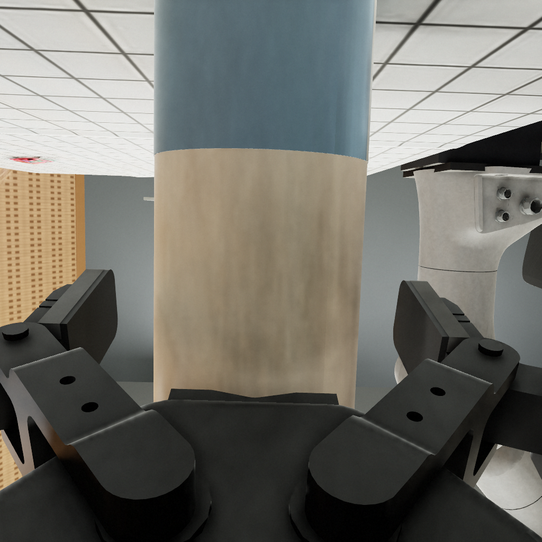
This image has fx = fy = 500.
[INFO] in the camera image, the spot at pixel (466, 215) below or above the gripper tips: above
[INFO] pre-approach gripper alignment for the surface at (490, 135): 185 millimetres right, then 18 millimetres up
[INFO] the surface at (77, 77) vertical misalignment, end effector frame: 63 millimetres up
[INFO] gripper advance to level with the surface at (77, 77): 137 millimetres
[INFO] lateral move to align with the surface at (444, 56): 77 millimetres right
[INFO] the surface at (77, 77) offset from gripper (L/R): 96 millimetres left
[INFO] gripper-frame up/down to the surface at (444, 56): 71 millimetres up
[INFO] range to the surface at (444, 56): 208 millimetres
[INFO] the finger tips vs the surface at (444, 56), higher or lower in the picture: lower
